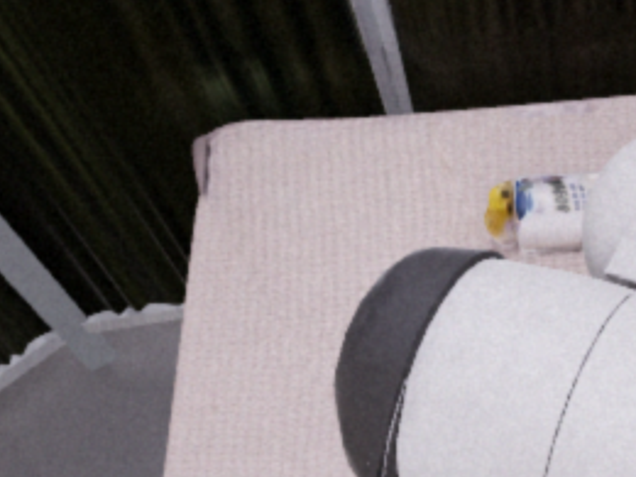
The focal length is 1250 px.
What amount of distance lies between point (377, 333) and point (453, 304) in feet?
0.103

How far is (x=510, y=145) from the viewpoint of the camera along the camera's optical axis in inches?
50.44

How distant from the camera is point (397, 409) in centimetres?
47.6

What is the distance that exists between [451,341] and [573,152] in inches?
32.58

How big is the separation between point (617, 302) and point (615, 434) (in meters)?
0.057

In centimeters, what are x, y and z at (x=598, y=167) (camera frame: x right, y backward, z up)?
(28.2, -124.3, 7.1)

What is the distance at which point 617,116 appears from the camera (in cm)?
126.9

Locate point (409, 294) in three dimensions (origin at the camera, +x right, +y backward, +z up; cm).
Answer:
(3.5, -48.5, -2.2)

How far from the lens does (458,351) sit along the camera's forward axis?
18.30 inches

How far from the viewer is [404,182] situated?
1.288m

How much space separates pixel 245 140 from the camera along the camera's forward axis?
4.469 feet

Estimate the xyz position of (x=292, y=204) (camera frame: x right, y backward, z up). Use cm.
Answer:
(-2.5, -130.6, 3.5)

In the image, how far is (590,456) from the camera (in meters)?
0.432

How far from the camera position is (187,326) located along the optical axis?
1260mm

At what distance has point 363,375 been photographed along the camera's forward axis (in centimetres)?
48.5
